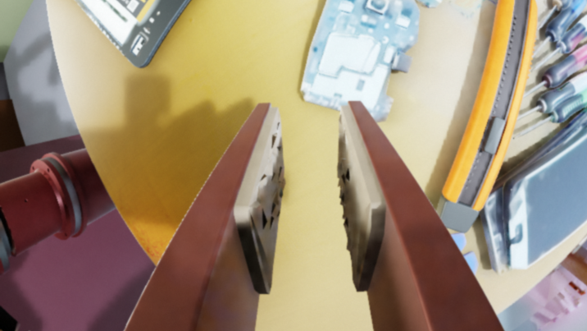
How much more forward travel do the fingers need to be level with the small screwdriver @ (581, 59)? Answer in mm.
In the gripper's forward direction, the gap from the tips to the small screwdriver @ (581, 59) measures 59 mm.
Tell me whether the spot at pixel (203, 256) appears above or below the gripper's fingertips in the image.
The spot at pixel (203, 256) appears below the gripper's fingertips in the image.
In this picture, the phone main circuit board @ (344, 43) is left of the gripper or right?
The lateral correction needed for the phone main circuit board @ (344, 43) is to the right.
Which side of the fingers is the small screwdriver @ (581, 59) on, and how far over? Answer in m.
For the fingers to line up with the small screwdriver @ (581, 59), the hand should shift 0.193 m right.
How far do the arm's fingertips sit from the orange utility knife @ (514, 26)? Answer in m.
Straight-line range from the fingertips to the orange utility knife @ (514, 26): 0.140 m.
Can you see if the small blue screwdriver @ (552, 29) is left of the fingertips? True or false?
false
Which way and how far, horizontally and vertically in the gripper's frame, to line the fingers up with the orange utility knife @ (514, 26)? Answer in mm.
The sideways and vertical offset from the gripper's axis to the orange utility knife @ (514, 26) is 119 mm right and 39 mm up.
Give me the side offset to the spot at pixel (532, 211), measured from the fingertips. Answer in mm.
I need to move sideways to line up with the spot at pixel (532, 211), and the move is 139 mm right.
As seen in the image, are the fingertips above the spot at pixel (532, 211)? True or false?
True.
